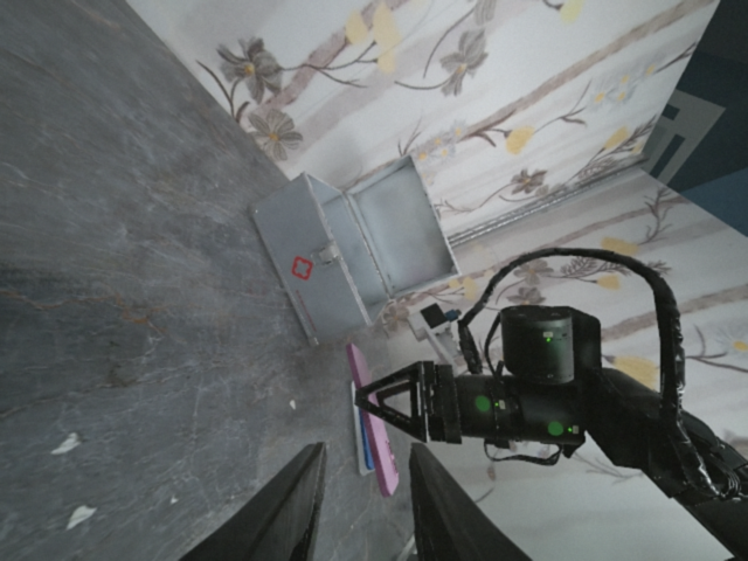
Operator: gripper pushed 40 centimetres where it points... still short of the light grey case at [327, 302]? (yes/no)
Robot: No
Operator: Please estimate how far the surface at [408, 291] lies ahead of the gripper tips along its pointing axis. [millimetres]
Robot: 406 millimetres
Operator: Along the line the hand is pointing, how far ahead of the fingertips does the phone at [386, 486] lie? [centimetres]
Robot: 11.9 centimetres
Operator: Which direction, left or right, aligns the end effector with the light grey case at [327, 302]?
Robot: Left
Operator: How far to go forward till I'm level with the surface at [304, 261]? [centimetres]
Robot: 28.6 centimetres
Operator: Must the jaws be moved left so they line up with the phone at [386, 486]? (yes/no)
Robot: No
